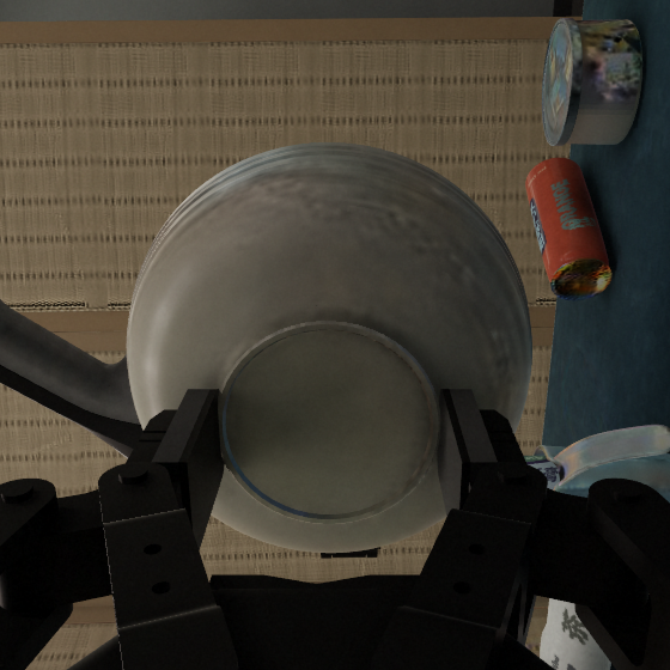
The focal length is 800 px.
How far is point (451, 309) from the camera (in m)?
0.18
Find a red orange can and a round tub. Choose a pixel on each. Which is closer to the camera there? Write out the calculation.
Red orange can: pixel (586, 268), depth ≈ 71.8 cm
Round tub: pixel (619, 65), depth ≈ 64.5 cm
Depths: 64.5 < 71.8
Closer to the camera: round tub
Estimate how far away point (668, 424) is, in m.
0.60
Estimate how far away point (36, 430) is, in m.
1.37
